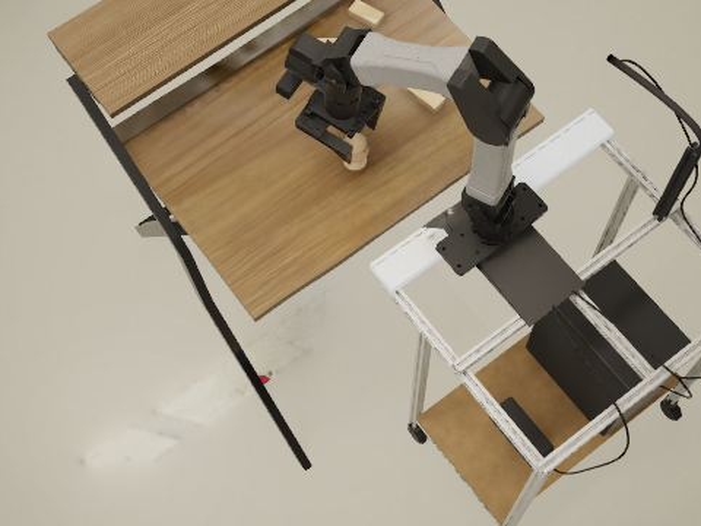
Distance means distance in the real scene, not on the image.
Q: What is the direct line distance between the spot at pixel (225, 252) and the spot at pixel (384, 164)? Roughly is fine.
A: Looks like 0.3 m.
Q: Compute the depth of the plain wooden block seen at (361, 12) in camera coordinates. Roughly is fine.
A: The depth is 2.1 m.
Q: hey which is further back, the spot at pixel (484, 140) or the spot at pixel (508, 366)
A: The spot at pixel (508, 366) is farther.
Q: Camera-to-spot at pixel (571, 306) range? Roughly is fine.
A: Around 2.1 m.
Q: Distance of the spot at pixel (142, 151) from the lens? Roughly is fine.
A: I'd say 2.0 m.
